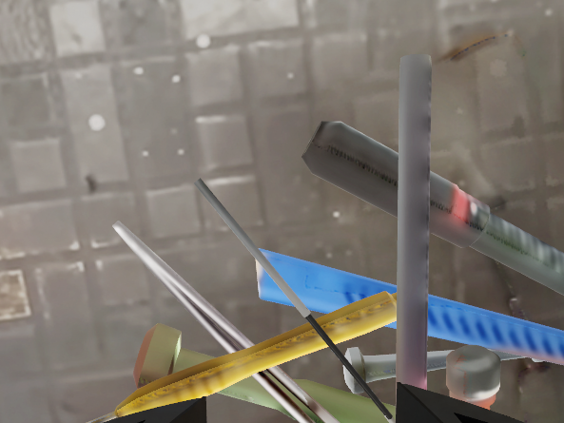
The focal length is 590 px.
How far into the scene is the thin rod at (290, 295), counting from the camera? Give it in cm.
16.2 centimetres

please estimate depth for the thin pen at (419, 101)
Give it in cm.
15.6 centimetres

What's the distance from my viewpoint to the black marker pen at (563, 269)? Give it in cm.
17.2 centimetres

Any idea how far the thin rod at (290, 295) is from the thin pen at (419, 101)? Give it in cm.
6.2 centimetres

